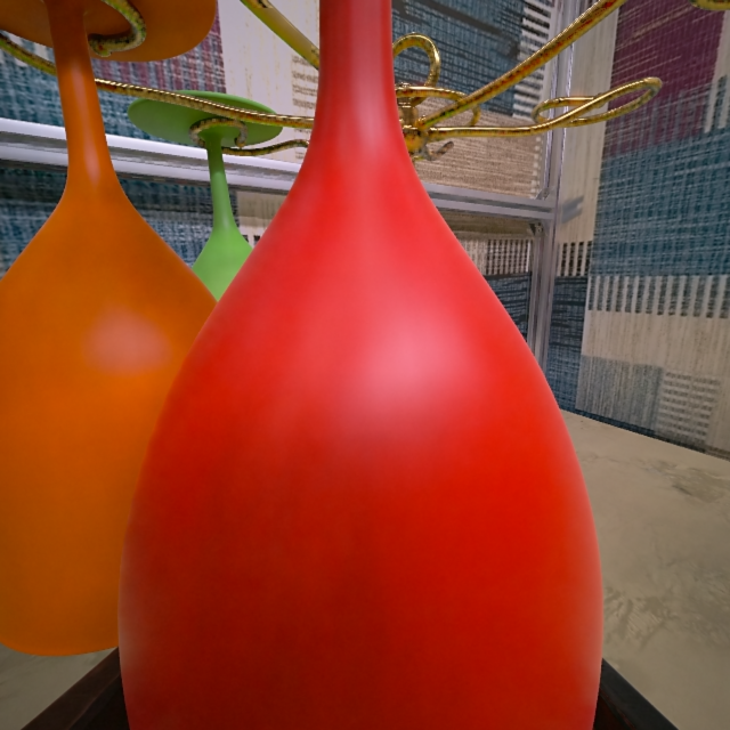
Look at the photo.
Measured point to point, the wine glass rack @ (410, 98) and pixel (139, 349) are 133 millimeters apart.
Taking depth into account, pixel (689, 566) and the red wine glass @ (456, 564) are 435 millimeters apart.
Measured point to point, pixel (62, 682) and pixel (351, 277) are 367 millimeters apart.
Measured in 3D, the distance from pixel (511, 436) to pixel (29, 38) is 181 millimeters.
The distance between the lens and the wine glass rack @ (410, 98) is 143 millimeters.
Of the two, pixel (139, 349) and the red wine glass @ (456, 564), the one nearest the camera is the red wine glass @ (456, 564).
